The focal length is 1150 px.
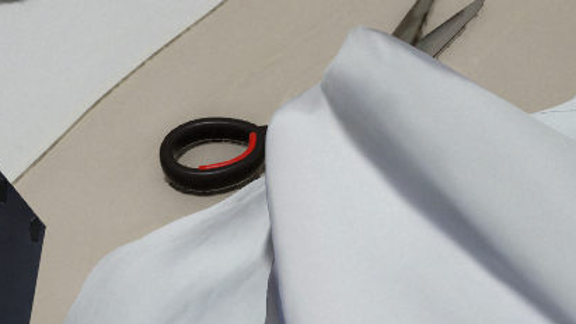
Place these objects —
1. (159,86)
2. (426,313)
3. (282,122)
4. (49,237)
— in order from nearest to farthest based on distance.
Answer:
1. (426,313)
2. (282,122)
3. (49,237)
4. (159,86)

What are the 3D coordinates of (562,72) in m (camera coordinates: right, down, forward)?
(0.125, -0.041, 0.528)

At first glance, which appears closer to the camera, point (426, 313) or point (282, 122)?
point (426, 313)

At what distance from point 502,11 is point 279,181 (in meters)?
0.309

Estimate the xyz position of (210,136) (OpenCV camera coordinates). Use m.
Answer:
(-0.034, -0.011, 0.506)

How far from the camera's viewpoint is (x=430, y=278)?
0.250m

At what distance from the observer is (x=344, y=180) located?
265mm

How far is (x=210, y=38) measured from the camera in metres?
0.552

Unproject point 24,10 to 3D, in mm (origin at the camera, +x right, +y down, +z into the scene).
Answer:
(-131, -75, 568)

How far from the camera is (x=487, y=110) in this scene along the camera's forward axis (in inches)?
10.57

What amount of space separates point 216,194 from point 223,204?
13.1 cm

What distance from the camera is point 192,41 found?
552 millimetres

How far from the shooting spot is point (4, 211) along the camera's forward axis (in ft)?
0.807

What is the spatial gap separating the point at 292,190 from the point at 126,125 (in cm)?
25.9

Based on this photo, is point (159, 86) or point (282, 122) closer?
point (282, 122)

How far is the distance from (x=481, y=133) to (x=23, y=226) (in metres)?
0.106

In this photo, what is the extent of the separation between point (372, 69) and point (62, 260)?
0.237 m

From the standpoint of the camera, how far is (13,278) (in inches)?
9.81

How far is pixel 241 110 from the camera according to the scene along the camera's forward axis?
521mm

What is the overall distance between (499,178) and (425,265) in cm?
2.8

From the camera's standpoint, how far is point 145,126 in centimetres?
51.7

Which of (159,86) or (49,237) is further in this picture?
(159,86)

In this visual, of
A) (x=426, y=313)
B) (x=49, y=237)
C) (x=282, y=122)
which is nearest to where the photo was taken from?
(x=426, y=313)
